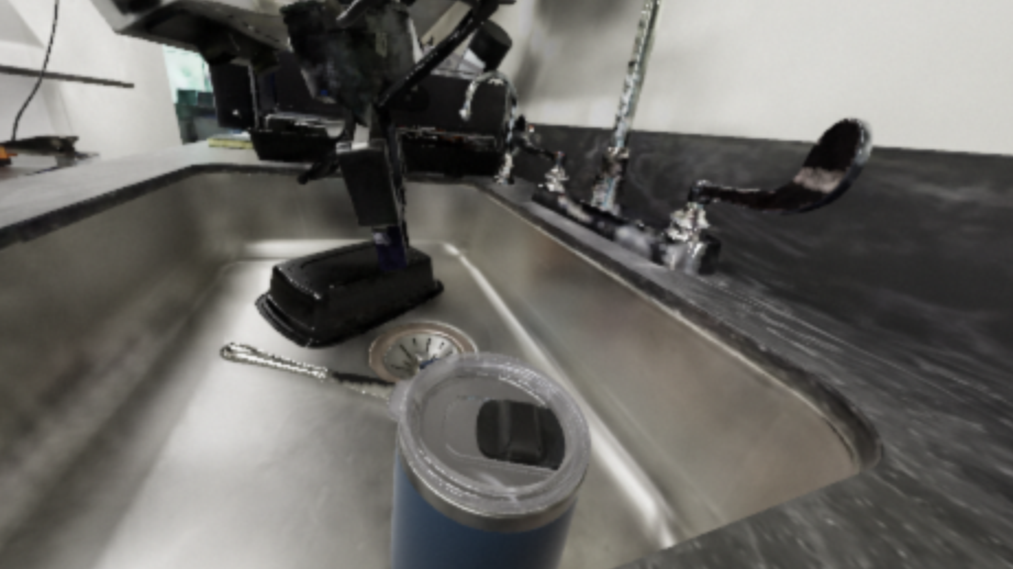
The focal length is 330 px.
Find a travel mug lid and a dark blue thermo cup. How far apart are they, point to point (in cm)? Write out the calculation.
Travel mug lid: at (508, 433), depth ≈ 15.0 cm
Dark blue thermo cup: at (449, 545), depth ≈ 12.6 cm
Difference across the image ≈ 3.9 cm
Depth difference = 15.0 - 12.6 = 2.4 cm
Distance = √(difference across the image² + depth difference²) = √(3.9² + 2.4²) = 4.6 cm
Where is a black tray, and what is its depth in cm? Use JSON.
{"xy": [295, 306], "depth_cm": 36.1}
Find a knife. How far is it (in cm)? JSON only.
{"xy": [385, 387], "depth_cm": 30.3}
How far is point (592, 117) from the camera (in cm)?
48.1
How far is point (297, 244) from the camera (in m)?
0.545
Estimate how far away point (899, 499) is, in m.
0.096
